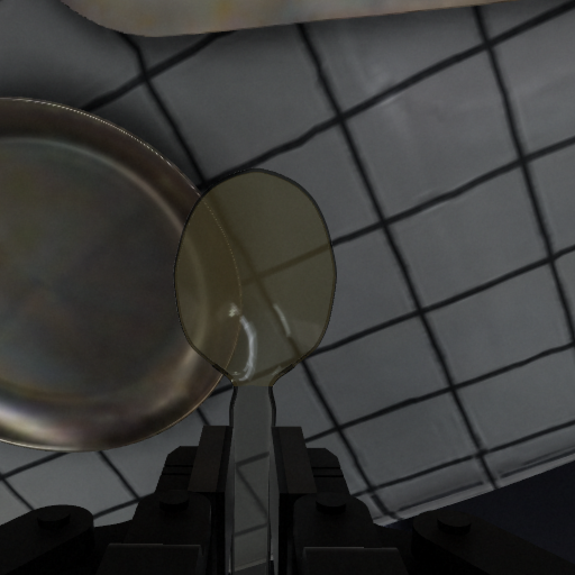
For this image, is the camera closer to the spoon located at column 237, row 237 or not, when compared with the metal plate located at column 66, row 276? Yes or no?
yes
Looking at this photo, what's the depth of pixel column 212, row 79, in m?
0.213 meters from the camera.
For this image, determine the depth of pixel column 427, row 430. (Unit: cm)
The camera is 28.3 centimeters from pixel column 427, row 430.
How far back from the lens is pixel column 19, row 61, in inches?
It's about 8.2 inches away.
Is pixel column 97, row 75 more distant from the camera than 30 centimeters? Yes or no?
no
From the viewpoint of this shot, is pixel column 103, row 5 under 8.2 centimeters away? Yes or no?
no
